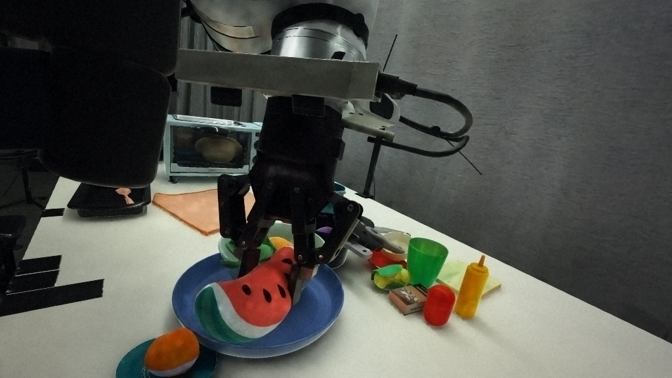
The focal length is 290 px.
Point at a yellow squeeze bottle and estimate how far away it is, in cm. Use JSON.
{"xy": [463, 309], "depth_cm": 50.4}
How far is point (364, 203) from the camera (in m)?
1.059
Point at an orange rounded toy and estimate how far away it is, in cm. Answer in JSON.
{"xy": [178, 354], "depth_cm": 30.4}
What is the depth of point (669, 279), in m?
0.688
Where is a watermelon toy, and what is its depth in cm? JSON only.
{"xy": [247, 310], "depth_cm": 19.9}
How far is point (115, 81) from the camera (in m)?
0.081
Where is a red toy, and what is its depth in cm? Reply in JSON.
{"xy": [436, 312], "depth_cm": 46.7}
